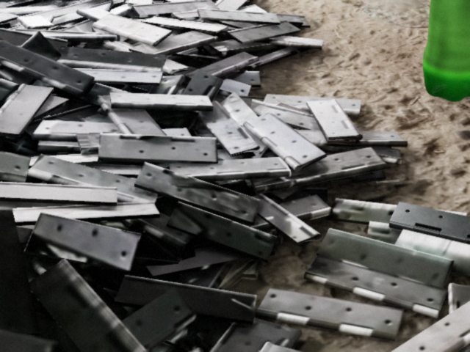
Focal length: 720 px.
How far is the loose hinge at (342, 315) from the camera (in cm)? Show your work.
Actual span: about 12.0 cm
Endpoints: (262, 301), (400, 325)
Span in pixels = sqrt((400 - 262)^2 + (325 - 301)^2) = 140 px
Distance from the camera = focal length * actual span / span in pixels = 720 * 12.0 / 140 = 61.7 cm
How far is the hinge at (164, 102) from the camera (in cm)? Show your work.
Actual span: about 11.8 cm
Endpoints: (110, 100), (211, 104)
Span in pixels = sqrt((211 - 110)^2 + (104 - 100)^2) = 101 px
Distance from the camera = focal length * actual span / span in pixels = 720 * 11.8 / 101 = 84.1 cm
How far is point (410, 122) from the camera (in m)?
0.880
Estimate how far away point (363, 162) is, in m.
0.760
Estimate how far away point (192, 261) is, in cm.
65.2
